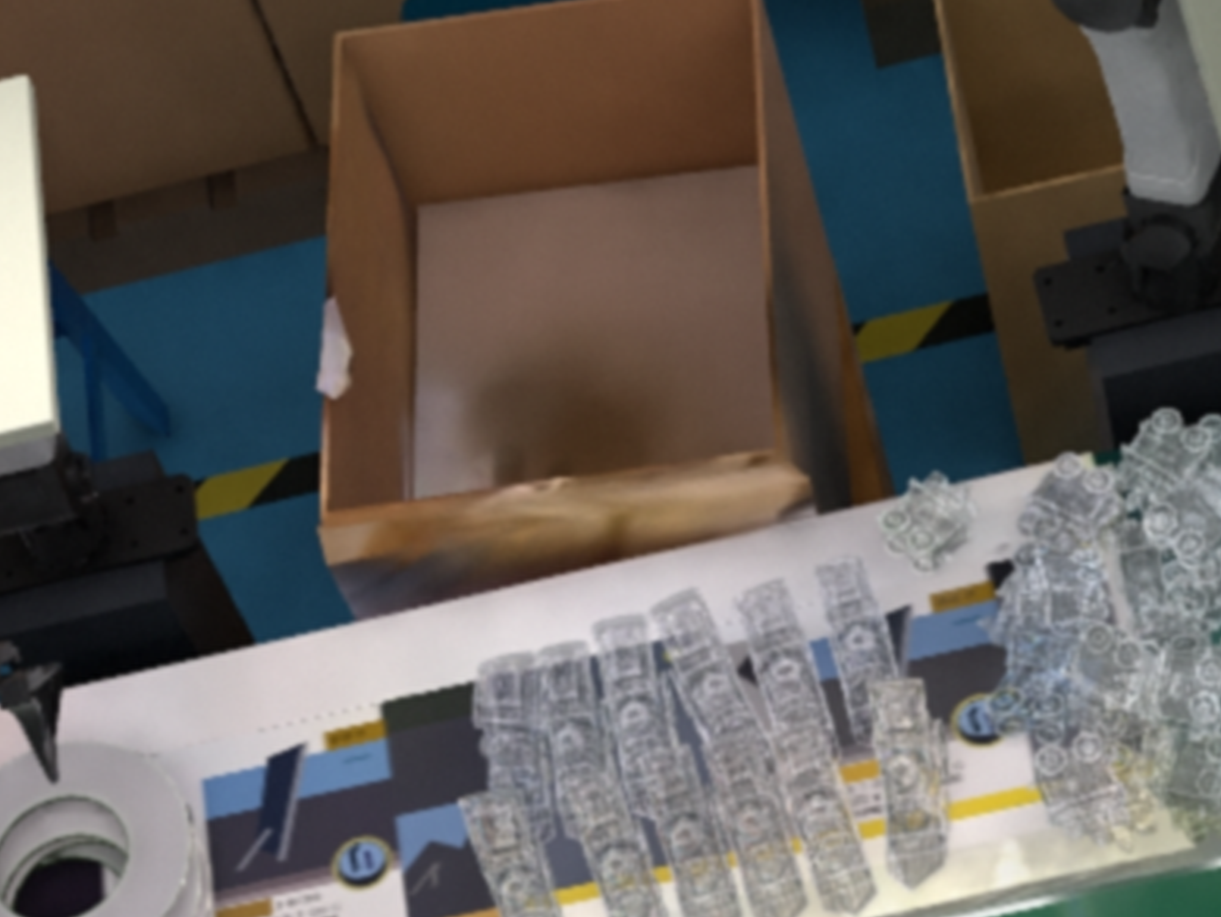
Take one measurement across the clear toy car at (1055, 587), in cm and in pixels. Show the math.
Actual span ≈ 6.8 cm
Edges: (1004, 587), (1101, 587)
Span in the image = 1101 - 1004 = 97 px
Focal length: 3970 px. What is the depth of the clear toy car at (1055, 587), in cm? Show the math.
Distance = focal length × actual span / span in the image = 3970 × 6.8 / 97 = 278.3 cm
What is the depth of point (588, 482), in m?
2.872
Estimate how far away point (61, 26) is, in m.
3.878
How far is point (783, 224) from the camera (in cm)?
305.1
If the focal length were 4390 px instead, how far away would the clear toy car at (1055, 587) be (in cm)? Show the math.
Distance = focal length × actual span / span in the image = 4390 × 6.8 / 97 = 307.8 cm
